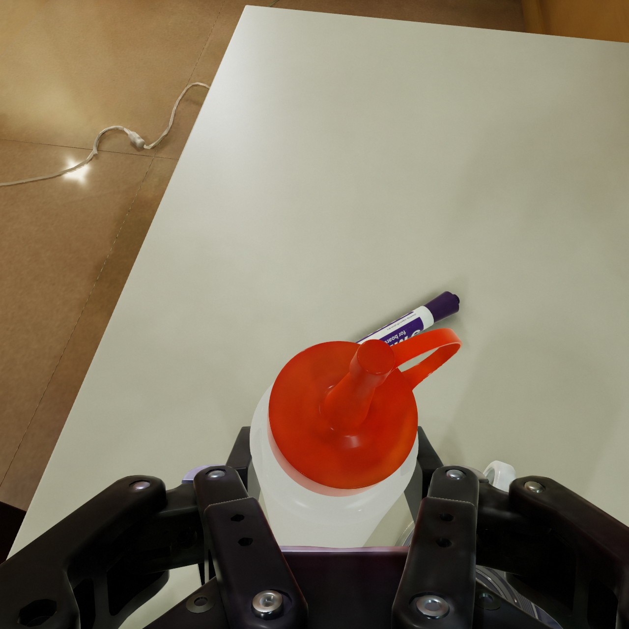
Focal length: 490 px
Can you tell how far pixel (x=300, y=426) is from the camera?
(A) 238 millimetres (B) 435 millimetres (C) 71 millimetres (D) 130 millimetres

D

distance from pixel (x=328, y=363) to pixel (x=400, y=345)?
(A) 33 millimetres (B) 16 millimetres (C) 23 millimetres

A

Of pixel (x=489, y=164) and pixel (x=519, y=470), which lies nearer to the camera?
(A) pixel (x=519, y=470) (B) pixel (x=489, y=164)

A

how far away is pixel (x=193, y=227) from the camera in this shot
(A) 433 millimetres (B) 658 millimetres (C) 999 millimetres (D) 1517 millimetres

A

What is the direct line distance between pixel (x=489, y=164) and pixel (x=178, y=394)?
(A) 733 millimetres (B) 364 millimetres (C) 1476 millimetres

B

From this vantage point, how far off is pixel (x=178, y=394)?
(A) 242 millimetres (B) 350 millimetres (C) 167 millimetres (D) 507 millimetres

B

